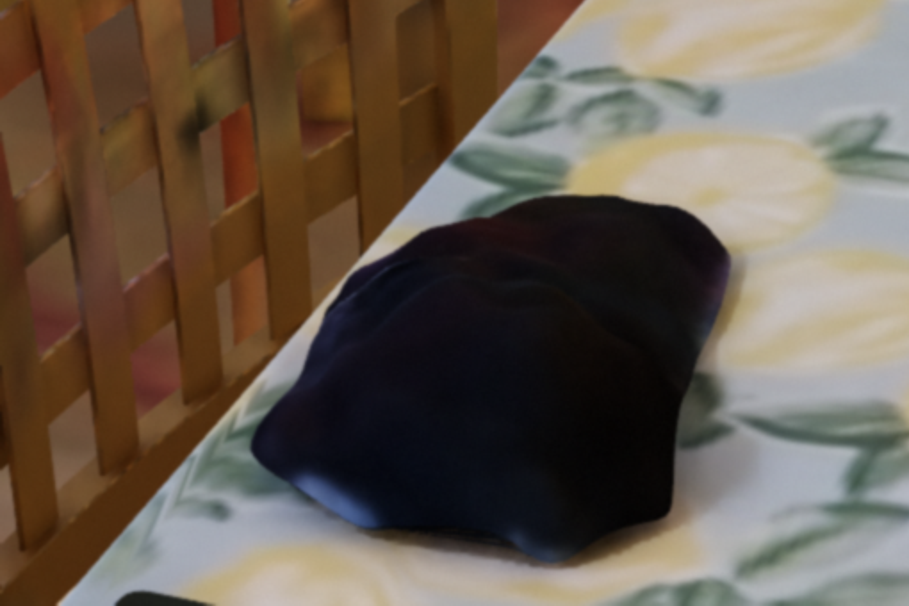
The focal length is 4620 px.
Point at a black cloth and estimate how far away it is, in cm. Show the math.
Position in the image: (473, 330)
Edge pixels: (322, 318), (680, 408)
Apparent size = sqrt((680 - 322)^2 + (408 - 318)^2) = 369 px
True size ≈ 9.7 cm
Depth = focal length * true size / apparent size = 4620 * 9.7 / 369 = 121.4 cm
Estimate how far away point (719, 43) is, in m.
1.397
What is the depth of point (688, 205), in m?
1.306
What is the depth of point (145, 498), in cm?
166.3
